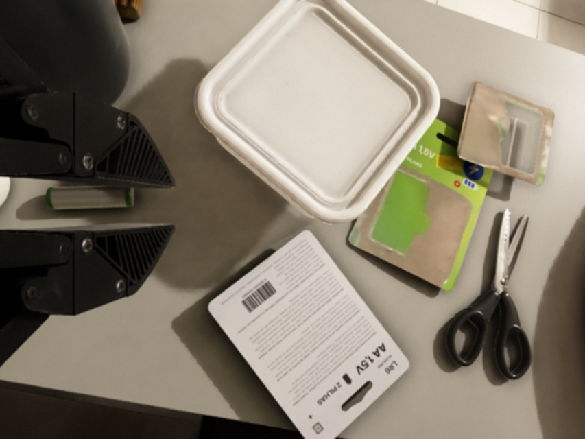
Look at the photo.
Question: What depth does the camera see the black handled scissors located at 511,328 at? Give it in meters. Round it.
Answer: 0.30 meters

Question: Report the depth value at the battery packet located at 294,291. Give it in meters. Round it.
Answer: 0.27 meters

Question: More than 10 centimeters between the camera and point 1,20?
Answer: yes

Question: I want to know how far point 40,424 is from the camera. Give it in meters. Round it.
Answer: 1.15 meters

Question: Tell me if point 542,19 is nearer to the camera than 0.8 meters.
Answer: no

